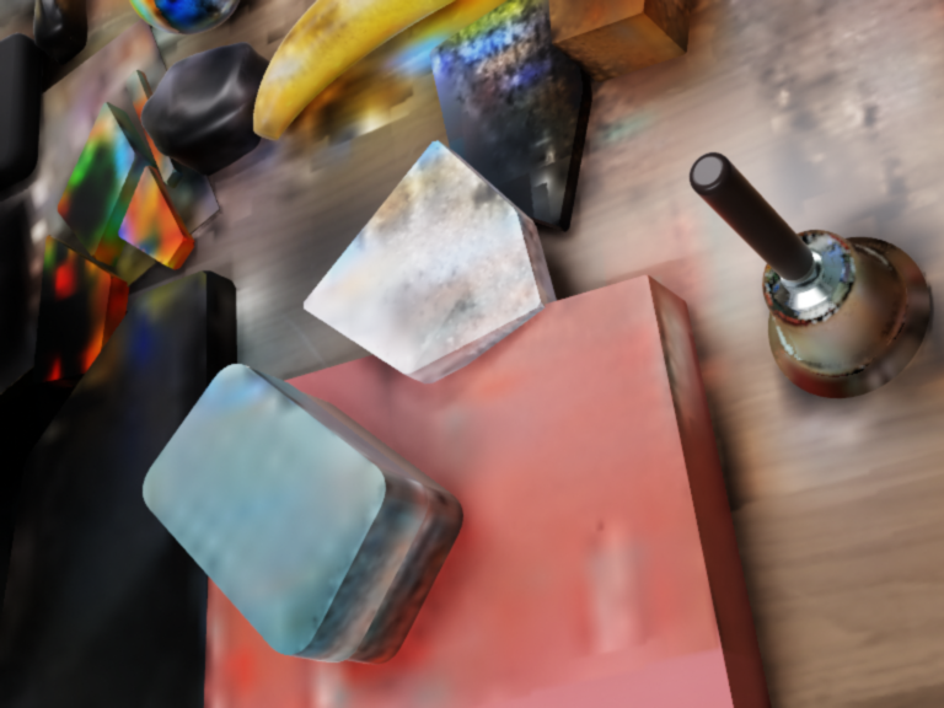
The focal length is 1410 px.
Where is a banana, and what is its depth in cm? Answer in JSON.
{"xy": [328, 52], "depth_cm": 67.7}
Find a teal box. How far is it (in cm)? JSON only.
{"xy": [289, 545], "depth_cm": 51.5}
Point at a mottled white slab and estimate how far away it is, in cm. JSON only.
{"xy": [450, 264], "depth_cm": 56.8}
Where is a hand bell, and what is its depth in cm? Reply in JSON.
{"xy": [870, 314], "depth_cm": 49.0}
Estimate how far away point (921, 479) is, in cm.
49.0
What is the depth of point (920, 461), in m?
0.492
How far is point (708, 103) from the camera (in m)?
0.584
